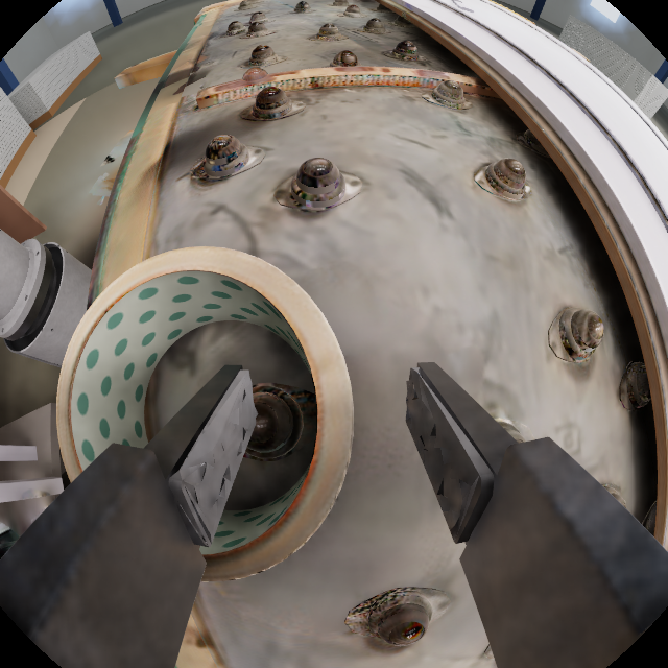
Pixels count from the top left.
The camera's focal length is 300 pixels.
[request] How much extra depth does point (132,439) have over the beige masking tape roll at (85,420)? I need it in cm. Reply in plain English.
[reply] Something like 2.3 centimetres.
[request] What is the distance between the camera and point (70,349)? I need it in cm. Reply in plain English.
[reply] 6.8 centimetres, roughly.
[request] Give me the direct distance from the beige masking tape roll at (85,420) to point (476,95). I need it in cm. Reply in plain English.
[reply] roughly 33.4 centimetres
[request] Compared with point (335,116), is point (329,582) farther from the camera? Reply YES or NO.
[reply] NO
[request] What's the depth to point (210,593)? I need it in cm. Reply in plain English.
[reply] Somewhere near 8.4 centimetres.
